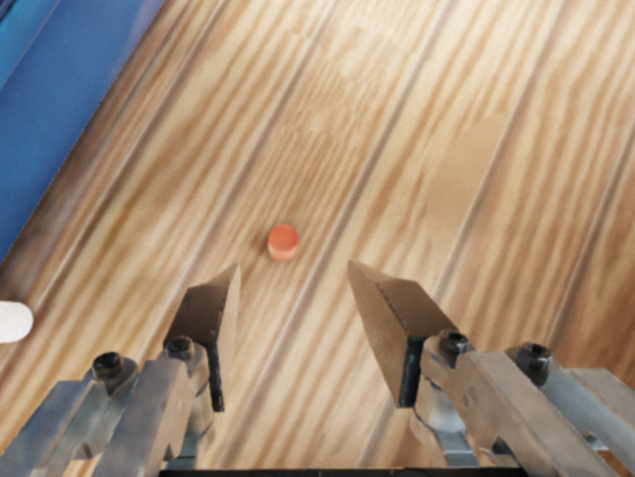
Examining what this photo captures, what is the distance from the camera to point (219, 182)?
0.216m

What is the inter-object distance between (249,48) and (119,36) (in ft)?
0.267

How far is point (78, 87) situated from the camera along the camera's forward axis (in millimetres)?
192

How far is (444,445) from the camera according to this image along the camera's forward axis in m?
0.070

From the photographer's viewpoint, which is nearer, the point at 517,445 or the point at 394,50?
the point at 517,445

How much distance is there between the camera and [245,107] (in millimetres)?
230

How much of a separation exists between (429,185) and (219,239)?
0.441 ft

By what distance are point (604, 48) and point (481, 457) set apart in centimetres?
27.0

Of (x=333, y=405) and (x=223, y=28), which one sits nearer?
(x=333, y=405)

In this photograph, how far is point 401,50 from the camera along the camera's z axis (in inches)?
9.91

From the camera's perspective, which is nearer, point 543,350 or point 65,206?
point 543,350

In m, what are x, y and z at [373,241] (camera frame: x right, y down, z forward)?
(0.031, 0.003, 0.219)

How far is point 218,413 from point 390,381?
137mm

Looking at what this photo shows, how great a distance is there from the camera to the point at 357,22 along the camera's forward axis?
0.830ft

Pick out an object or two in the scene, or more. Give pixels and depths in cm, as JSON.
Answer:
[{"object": "blue wire cage", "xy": [10, 124], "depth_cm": 15.8}, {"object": "orange plunger cap", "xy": [288, 246], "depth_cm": 18.8}]

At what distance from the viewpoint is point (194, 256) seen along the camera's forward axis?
0.668ft

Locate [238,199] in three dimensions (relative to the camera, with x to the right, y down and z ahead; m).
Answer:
(-0.051, -0.024, 0.215)

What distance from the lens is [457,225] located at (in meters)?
0.228
